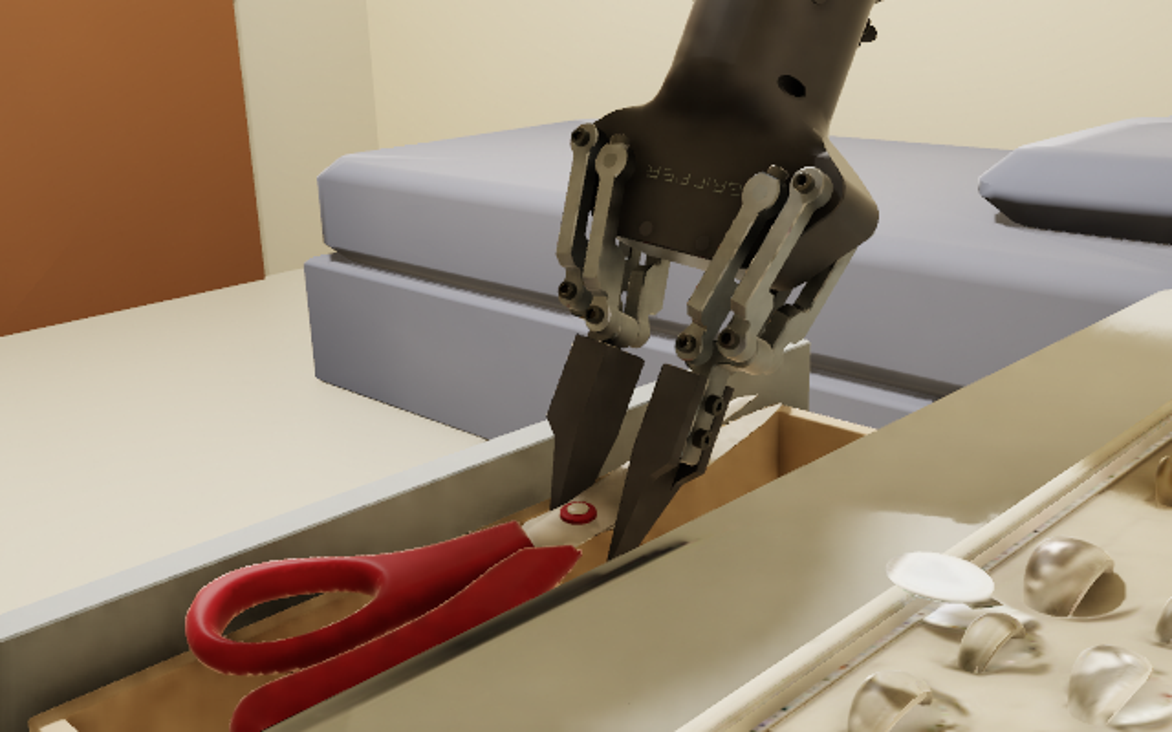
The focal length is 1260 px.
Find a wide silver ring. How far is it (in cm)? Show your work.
Pixel: (1055, 559)
Edges: (1034, 548), (1083, 595)
Size in the image = √((1083 − 1034)² + (595 − 548)²) = 68 px
Actual size ≈ 1.2 cm
Distance from the camera = focal length × actual size / size in the image = 1260 × 1.2 / 68 = 22.2 cm
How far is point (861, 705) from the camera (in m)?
0.180
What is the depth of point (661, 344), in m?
2.054
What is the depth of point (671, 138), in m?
0.364
